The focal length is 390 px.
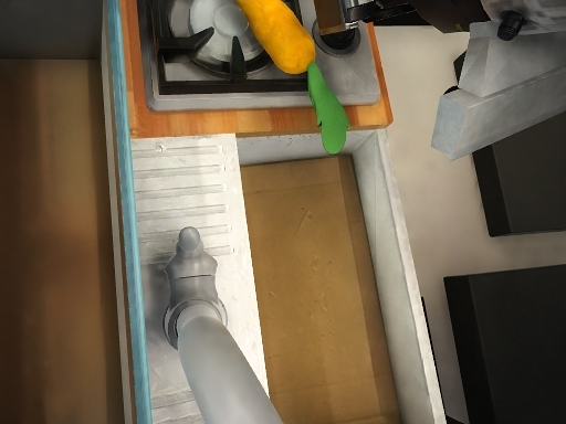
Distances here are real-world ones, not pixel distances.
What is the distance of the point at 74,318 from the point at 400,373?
32.6 centimetres

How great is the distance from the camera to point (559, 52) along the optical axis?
0.230m

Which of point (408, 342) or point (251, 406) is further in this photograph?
point (408, 342)

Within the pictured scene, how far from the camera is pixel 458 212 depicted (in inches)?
41.60

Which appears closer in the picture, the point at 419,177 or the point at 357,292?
the point at 357,292

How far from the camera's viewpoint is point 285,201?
448 millimetres

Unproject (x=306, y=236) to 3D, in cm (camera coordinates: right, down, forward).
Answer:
(2.7, 2.8, 44.2)

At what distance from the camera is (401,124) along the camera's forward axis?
1077 millimetres

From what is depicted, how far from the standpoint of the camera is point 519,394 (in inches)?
34.41

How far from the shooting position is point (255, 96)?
13.89 inches

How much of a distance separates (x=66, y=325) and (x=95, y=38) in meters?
0.158

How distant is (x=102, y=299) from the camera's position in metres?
0.208

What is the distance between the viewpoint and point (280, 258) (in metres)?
0.435

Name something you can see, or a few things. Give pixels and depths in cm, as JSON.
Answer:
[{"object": "faucet", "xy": [233, 392], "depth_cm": 11.5}, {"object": "tap lever", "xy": [205, 264], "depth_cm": 26.8}, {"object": "toy carrot", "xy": [280, 44], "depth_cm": 31.4}]

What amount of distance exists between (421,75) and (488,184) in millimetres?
363

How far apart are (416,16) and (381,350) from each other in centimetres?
101.4

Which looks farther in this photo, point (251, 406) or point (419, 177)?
point (419, 177)

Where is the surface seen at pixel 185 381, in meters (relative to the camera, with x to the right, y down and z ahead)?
(-0.076, 0.132, 0.304)
